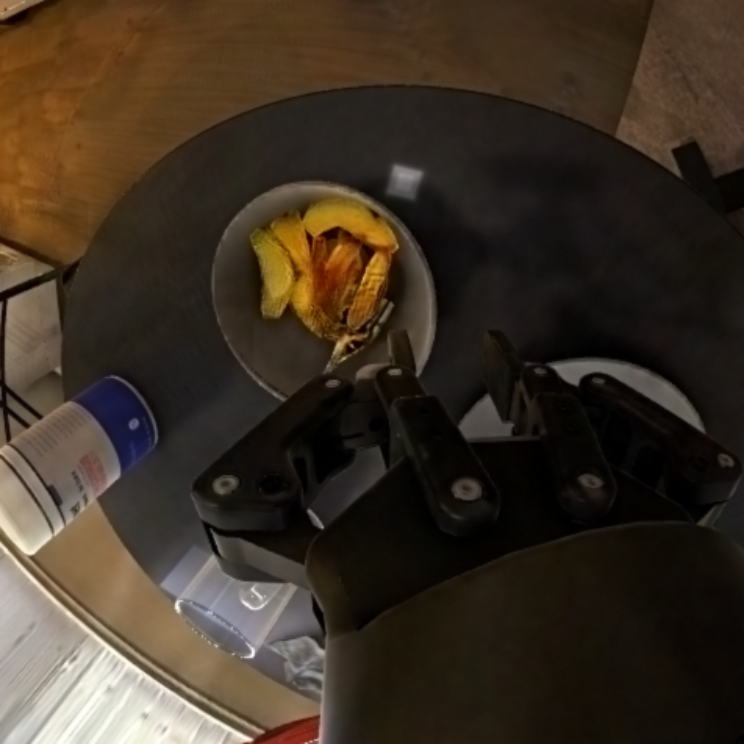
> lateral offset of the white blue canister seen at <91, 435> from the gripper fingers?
312 mm to the left, more or less.
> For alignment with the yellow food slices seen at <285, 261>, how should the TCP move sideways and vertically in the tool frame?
83 mm to the left and 16 mm up, then it's aligned.
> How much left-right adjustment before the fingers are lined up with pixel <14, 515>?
346 mm to the left.
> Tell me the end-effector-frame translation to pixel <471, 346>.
In the tool frame, the offset from the fingertips to pixel <471, 346> is 38 mm to the right, 39 mm down and 101 mm forward.
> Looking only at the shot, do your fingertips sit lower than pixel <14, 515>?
No.
